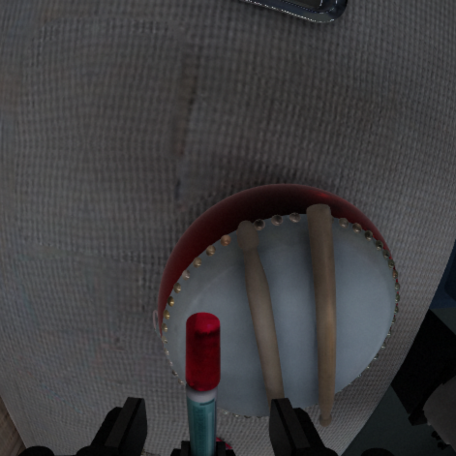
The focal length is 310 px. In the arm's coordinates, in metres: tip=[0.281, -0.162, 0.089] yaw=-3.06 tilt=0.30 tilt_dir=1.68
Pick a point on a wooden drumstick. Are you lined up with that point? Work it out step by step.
Wooden drumstick: pixel (328, 321)
Going straight down, the gripper lands at: (207, 385)
Error right in the picture ≈ 0.086 m
Error up in the picture ≈ -0.012 m (measured parallel to the ground, though from here the point appears above the landing spot)
Picture right, in the arm's axes = (cos(yaw), sin(yaw)) = (cos(-3.06), sin(-3.06)) = (-0.997, -0.082)
Picture up, in the arm's axes = (-sin(yaw), cos(yaw)) = (0.082, -0.997)
Move = error right · picture right + error up · picture up = 0.086 · (-0.997, -0.082) + (-0.012) · (0.082, -0.997) = (-0.087, 0.005) m
Goal = tip + move = (0.281, -0.162) + (-0.087, 0.005) = (0.194, -0.157) m
Distance to move = √((-0.087)² + 0.005²) = 0.087 m
Lined up (within 0.02 m)? 0.087 ≥ 0.02, so no
